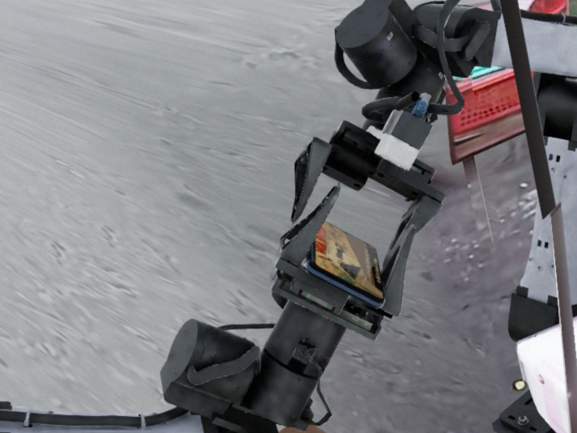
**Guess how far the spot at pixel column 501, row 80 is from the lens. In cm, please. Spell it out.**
Two hundred forty-two centimetres.

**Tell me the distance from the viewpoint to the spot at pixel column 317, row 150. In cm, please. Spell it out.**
One hundred six centimetres.

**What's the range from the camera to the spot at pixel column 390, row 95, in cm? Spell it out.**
One hundred eleven centimetres.

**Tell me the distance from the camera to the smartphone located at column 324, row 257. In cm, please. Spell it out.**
Ninety-eight centimetres.

